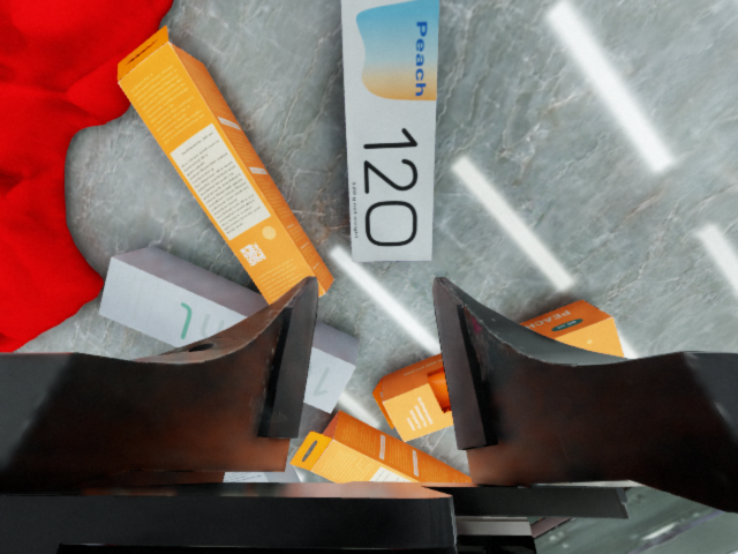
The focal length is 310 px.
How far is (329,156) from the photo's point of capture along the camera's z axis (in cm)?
20.2

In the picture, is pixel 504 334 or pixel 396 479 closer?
pixel 504 334

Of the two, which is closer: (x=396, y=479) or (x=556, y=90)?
(x=556, y=90)

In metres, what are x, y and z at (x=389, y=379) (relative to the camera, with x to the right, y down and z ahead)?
(0.016, 0.079, 0.238)

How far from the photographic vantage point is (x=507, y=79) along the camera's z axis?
7.26 inches

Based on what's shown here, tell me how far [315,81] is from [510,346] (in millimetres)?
194

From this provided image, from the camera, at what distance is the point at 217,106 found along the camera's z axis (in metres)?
0.179

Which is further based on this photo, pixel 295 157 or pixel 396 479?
pixel 396 479

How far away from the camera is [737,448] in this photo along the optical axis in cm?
2.6

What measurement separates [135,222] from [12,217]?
2.63 inches

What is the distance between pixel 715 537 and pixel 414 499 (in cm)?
44.0

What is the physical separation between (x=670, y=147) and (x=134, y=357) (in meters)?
0.413

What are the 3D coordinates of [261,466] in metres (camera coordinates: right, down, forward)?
(-0.031, 0.054, 0.087)

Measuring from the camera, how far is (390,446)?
0.252m

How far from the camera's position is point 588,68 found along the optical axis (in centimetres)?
18.1

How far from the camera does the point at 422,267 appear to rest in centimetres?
22.0

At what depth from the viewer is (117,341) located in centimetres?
25.1
